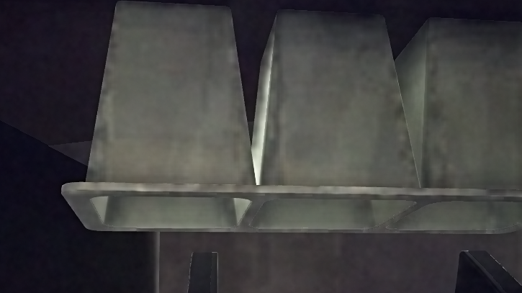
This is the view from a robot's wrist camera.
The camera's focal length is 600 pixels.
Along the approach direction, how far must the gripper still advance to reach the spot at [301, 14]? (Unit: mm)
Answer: 17 mm
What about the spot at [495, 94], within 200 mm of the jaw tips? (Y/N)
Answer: Y
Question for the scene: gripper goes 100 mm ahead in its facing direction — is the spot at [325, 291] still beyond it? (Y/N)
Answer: Y
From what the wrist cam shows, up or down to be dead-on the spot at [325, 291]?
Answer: down
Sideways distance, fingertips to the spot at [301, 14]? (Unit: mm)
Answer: left by 9 mm
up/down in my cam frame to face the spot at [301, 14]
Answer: up
